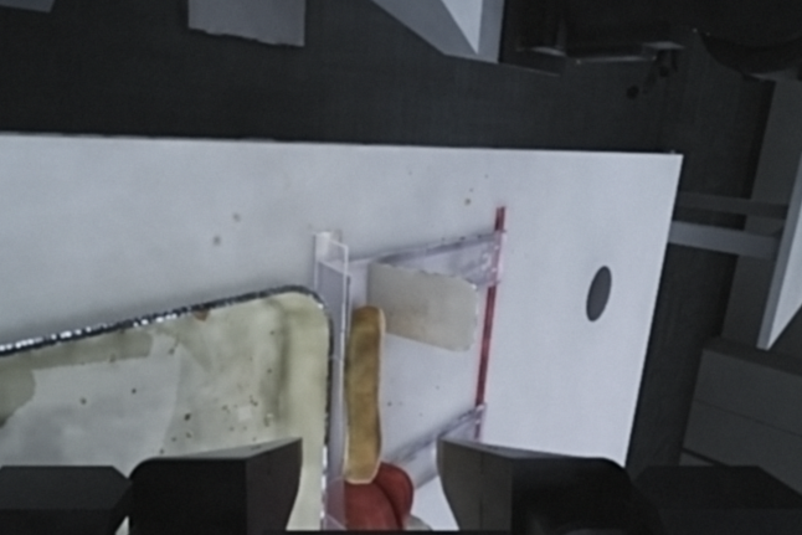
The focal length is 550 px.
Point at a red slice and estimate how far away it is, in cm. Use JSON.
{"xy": [402, 493], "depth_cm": 28.4}
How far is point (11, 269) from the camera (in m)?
0.182
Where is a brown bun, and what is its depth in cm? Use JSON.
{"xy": [356, 467], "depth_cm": 24.4}
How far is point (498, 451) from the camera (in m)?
0.150
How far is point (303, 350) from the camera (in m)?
0.267
